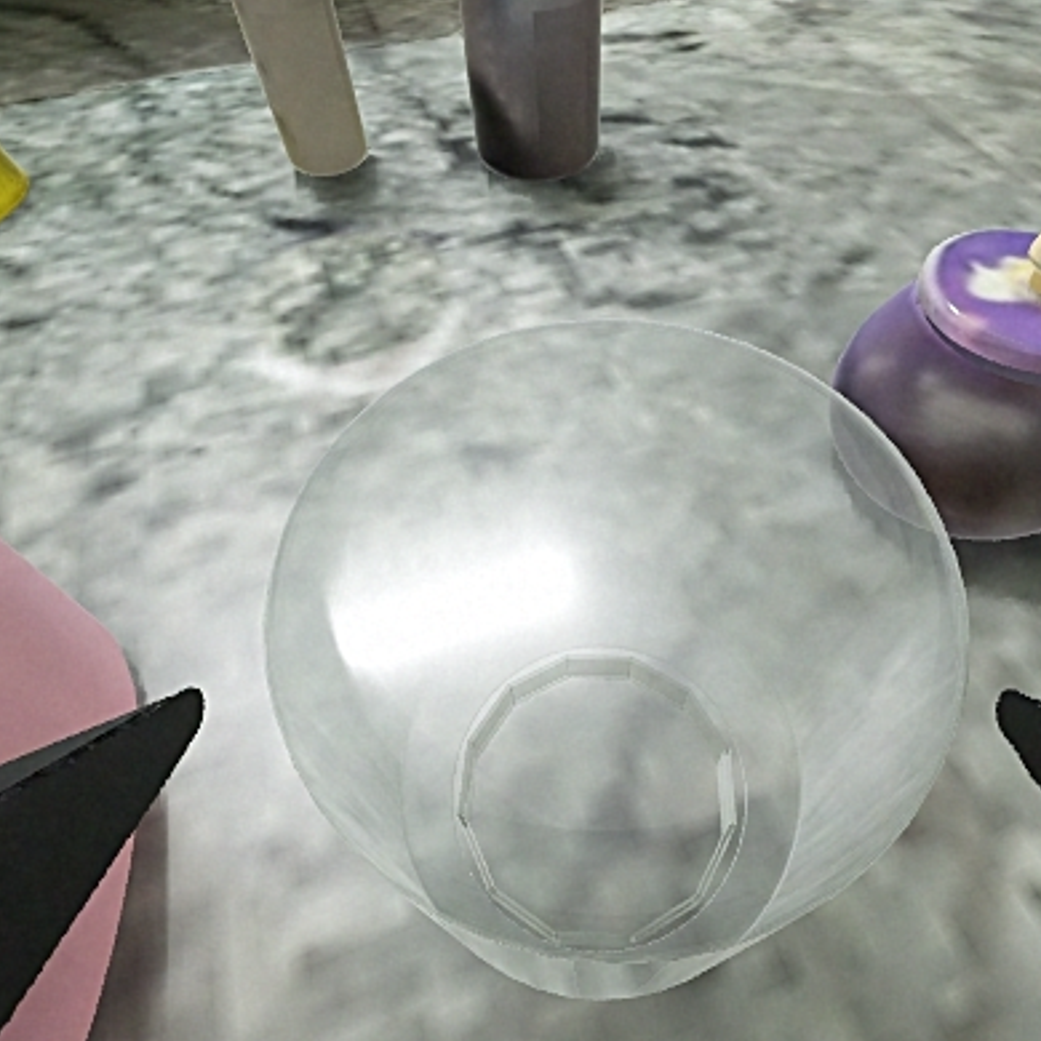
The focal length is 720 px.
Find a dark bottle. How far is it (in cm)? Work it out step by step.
Location: (521, 68)
Edge pixels: (462, 30), (600, 30)
Apparent size = 600 - 462 = 138 px
True size ≈ 6.3 cm
Depth = focal length × true size / apparent size = 720 × 6.3 / 138 = 32.9 cm
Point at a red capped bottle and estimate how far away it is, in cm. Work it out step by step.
Location: (332, 129)
Edge pixels: (253, 62), (341, 33)
Apparent size = √((341 - 253)² + (62 - 33)²) = 93 px
True size ≈ 4.3 cm
Depth = focal length × true size / apparent size = 720 × 4.3 / 93 = 33.3 cm
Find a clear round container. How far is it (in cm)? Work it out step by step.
Location: (545, 609)
Edge pixels: (317, 809), (912, 469)
Apparent size = √((912 - 317)² + (809 - 469)²) = 685 px
True size ≈ 8.3 cm
Depth = focal length × true size / apparent size = 720 × 8.3 / 685 = 8.7 cm
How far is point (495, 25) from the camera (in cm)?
31.9
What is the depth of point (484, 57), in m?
0.333
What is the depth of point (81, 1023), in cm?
14.4
